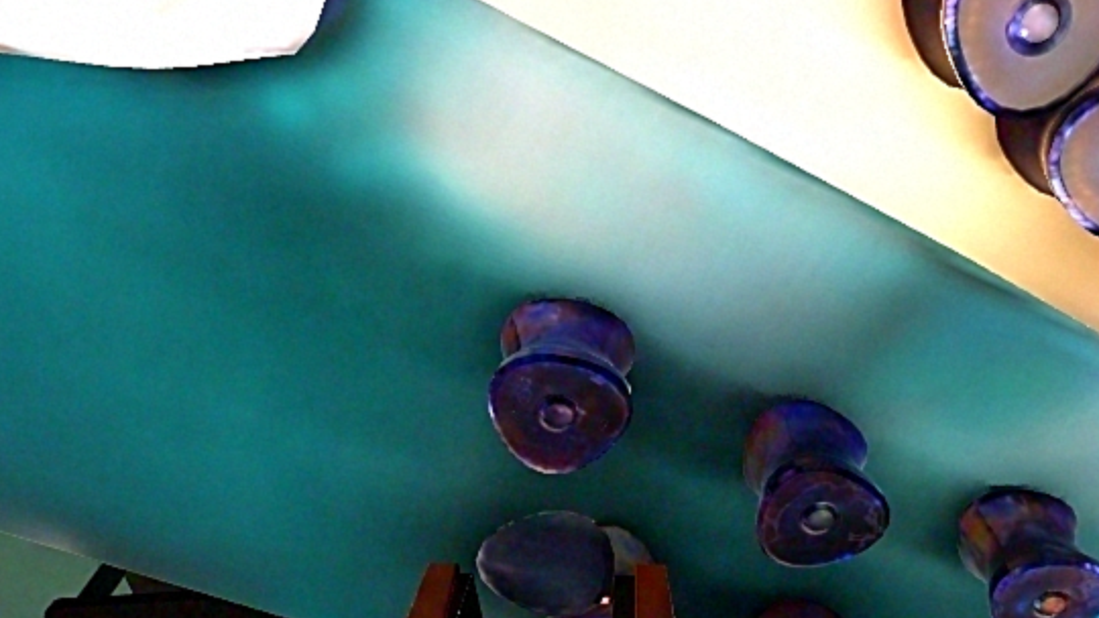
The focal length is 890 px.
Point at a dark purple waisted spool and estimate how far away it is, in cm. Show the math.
Position in the image: (800, 436)
Edges: (795, 398), (831, 562)
Apparent span = √((831 - 795)² + (562 - 398)²) = 168 px
Physical span ≈ 3.0 cm
Distance from the camera = focal length · physical span / apparent span = 890 · 3.0 / 168 = 15.9 cm
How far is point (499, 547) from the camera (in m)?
0.125
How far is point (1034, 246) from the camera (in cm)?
14.6
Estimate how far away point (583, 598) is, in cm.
13.0
